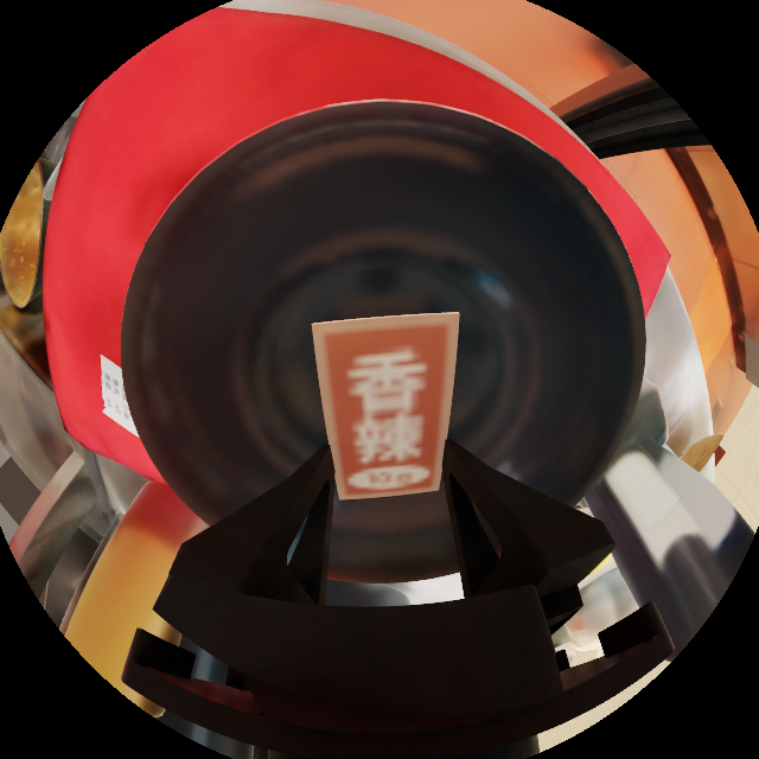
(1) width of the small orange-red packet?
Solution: 0.048 metres
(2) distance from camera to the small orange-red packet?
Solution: 0.102 metres
